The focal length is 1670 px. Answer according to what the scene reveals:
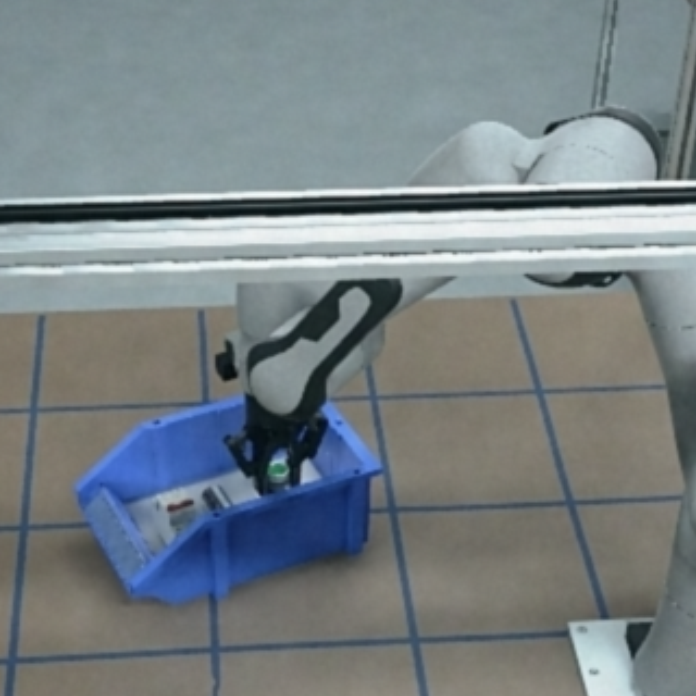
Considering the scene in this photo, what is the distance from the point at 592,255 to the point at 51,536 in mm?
1219

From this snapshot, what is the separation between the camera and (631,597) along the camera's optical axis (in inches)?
80.90

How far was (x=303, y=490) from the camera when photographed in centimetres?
200.1

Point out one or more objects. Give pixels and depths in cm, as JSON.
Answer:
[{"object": "blue plastic bin", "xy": [159, 449], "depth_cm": 211.5}]

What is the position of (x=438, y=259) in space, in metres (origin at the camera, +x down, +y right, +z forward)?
(-0.055, 0.057, 1.055)

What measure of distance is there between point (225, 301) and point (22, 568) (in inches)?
79.72

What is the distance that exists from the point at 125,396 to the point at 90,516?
31.4 cm

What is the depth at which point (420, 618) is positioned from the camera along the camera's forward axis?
201.5 centimetres

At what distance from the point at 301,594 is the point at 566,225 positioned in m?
1.078

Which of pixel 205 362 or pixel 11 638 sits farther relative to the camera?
pixel 205 362

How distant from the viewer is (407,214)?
1059 mm

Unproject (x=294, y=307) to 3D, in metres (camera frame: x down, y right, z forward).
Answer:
(-0.045, -0.060, 1.884)

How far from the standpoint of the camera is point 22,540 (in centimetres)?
211.0

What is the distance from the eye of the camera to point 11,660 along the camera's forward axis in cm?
194.1

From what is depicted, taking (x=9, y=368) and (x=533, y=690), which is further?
(x=9, y=368)

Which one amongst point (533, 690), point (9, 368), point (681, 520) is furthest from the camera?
point (9, 368)

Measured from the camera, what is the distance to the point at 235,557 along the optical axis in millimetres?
2022

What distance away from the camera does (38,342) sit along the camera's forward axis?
245.9cm
